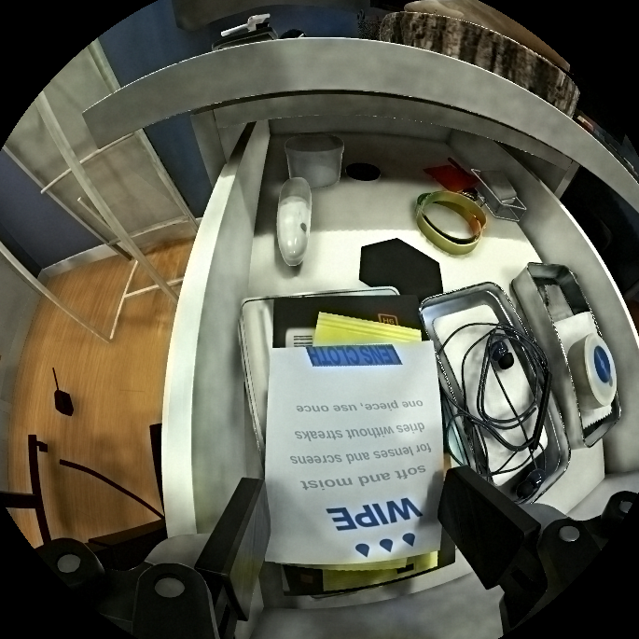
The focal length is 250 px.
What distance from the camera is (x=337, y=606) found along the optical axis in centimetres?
7.1

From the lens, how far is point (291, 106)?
0.389 feet

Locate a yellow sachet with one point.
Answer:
(354,578)

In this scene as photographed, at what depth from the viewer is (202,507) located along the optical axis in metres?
0.061

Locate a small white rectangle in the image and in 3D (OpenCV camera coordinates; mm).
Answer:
[357,461], at (12, 44, 68)

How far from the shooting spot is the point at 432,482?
64 mm

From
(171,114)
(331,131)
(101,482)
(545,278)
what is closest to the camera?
(171,114)

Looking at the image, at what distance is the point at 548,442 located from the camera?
106 mm

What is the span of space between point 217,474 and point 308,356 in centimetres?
6.1

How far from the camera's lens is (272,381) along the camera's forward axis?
0.081m

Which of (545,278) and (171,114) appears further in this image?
(545,278)

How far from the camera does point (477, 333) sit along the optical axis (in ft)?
0.477

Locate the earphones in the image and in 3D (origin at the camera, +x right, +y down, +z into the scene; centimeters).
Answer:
(502,353), at (11.6, 2.1, 12.8)

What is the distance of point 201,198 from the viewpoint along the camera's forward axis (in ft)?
2.988

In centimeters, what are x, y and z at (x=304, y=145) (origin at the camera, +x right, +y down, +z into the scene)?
(-1.3, -16.0, 19.1)

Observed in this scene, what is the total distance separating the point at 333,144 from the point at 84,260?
170.0 cm

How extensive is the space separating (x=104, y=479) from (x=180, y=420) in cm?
60.5

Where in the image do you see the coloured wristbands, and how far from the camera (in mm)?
(475, 222), 190 mm

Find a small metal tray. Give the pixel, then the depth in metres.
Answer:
(540, 315), 0.135 metres

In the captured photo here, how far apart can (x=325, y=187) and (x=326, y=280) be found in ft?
0.384

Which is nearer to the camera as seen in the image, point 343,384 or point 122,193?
point 343,384

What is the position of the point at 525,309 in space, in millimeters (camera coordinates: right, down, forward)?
(164, -9, 151)
